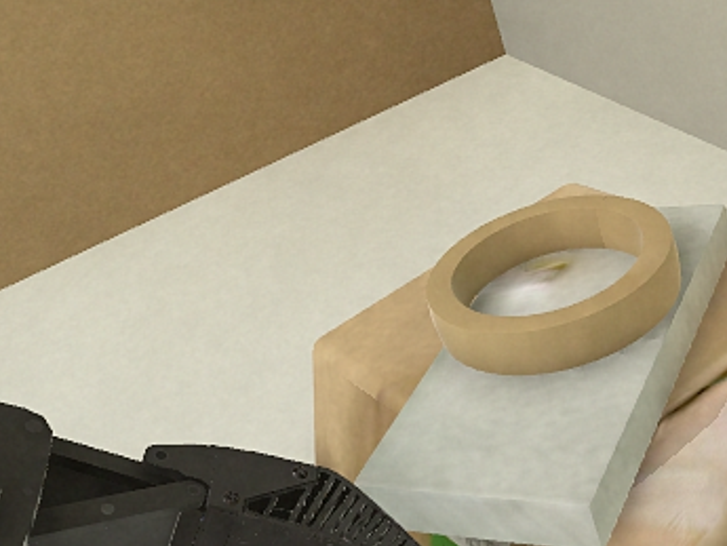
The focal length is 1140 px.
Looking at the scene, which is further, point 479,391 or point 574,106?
point 574,106

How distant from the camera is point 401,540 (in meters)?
0.329

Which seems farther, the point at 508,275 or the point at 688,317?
the point at 508,275

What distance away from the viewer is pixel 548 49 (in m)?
0.901

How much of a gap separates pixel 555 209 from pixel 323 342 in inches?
5.02

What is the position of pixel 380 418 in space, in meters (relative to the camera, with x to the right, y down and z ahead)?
(0.007, 0.062, 0.485)

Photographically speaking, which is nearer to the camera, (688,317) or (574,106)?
(688,317)

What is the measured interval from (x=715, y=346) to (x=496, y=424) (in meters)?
0.096

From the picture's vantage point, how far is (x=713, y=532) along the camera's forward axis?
0.407 meters

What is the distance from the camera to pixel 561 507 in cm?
35.3

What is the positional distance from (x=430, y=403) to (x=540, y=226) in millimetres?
100

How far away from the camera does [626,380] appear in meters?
0.393

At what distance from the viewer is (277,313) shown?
72.7 cm

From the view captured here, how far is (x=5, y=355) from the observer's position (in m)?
0.808

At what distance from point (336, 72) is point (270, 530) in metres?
0.670

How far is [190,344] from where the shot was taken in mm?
729

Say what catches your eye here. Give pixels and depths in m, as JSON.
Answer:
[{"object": "pale grey rectangular slab", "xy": [542, 473], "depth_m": 0.367}]

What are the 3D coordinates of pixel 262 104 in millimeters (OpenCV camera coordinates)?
(-81, -135, 933)
